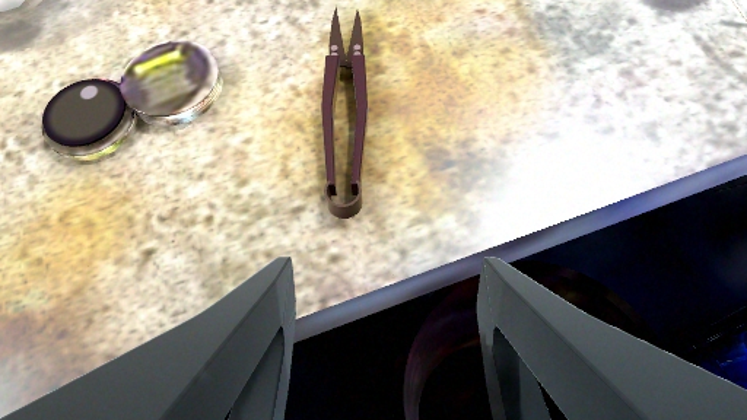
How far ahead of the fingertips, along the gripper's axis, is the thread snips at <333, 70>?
13.0 cm
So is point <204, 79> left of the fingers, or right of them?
left
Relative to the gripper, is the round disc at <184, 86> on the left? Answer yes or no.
yes
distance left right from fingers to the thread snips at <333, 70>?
left 1.9 cm
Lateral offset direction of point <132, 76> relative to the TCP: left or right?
left
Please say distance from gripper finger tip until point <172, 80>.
15.7 cm
